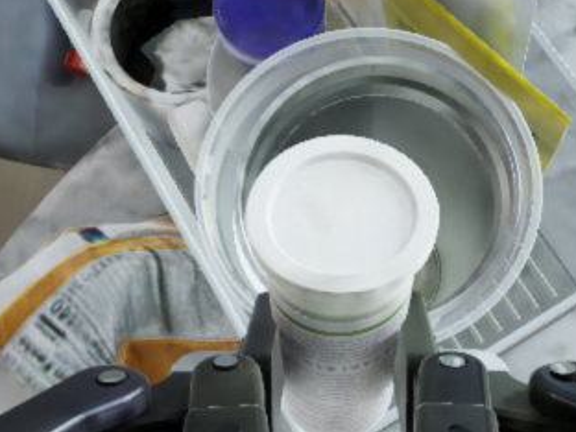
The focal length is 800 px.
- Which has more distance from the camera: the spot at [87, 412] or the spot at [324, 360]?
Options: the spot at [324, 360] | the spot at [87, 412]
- the spot at [324, 360]
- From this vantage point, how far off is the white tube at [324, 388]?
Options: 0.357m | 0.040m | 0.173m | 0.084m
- 0.173m
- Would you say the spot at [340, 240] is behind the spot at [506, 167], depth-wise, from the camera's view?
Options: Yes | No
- No
